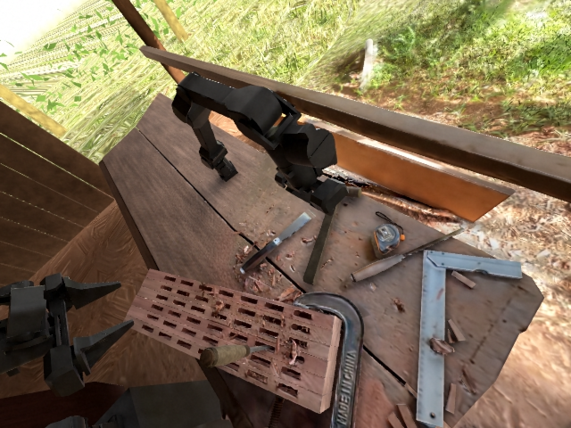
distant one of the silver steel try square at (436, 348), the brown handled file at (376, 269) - The brown handled file.
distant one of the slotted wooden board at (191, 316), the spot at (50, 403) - The spot at (50, 403).
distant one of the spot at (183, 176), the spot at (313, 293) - The spot at (183, 176).
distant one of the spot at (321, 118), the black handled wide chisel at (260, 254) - The spot at (321, 118).
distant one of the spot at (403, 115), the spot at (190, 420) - The spot at (190, 420).
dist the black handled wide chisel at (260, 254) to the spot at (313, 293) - 19.6 cm.
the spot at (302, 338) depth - 46.8 cm.
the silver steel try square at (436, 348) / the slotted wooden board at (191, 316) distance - 51.9 cm.
